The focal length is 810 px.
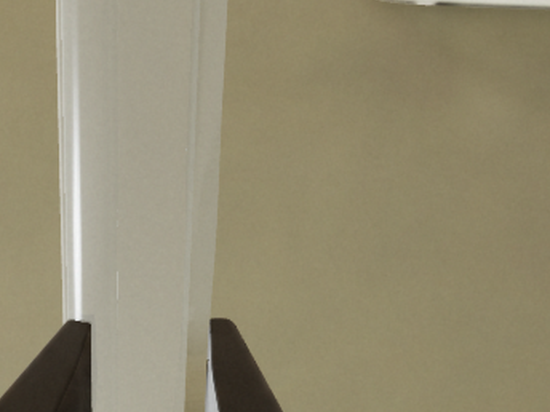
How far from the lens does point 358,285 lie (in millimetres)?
979

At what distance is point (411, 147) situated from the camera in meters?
0.977

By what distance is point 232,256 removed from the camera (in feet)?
3.152

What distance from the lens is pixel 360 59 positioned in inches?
37.97

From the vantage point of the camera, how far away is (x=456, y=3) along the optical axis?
3.025ft

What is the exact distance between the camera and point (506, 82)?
0.984 metres

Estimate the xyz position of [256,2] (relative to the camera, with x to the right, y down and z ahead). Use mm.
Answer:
(-22, -242, 947)

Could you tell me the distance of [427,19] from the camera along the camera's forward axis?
3.184 ft

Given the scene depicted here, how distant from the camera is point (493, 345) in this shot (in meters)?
0.999

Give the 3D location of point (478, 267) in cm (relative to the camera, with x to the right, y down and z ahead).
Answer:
(23.8, 7.0, 99.3)

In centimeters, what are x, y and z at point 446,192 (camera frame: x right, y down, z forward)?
(20.1, -1.8, 98.4)

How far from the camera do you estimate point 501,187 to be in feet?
3.250
